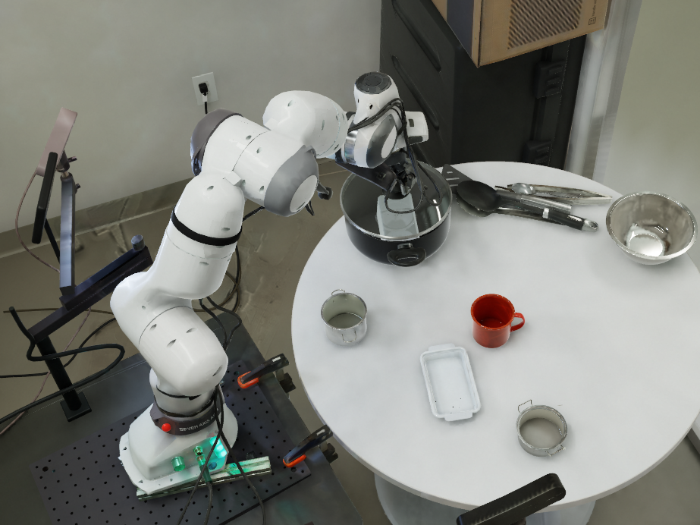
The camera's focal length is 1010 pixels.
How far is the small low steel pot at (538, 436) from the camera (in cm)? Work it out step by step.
Real span ≈ 10.0 cm
Opposite edges: (515, 427), (567, 427)
Span in the image = 567 - 515 = 52 px
Depth = focal length * real span / span in the image = 1010 * 10.0 / 52 = 194.2 cm
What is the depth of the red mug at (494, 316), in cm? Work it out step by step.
Real span ≈ 11.2 cm
Opposite edges: (473, 337), (510, 302)
Span in the image = sqrt((510 - 473)^2 + (337 - 302)^2) = 51 px
Depth = focal length * real span / span in the image = 1010 * 11.2 / 51 = 221.8 cm
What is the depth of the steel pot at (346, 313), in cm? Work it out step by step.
Real span ≈ 9.2 cm
Opposite edges: (321, 317), (365, 317)
Span in the image = 365 - 321 = 44 px
Depth = focal length * real span / span in the image = 1010 * 9.2 / 44 = 211.2 cm
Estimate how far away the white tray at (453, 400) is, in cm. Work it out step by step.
Real span ≈ 9.9 cm
Opposite edges: (426, 387), (473, 376)
Span in the image = sqrt((473 - 426)^2 + (387 - 376)^2) = 48 px
Depth = focal length * real span / span in the image = 1010 * 9.9 / 48 = 208.3 cm
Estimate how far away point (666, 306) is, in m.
2.192
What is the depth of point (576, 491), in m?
1.918
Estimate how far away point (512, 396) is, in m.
2.057
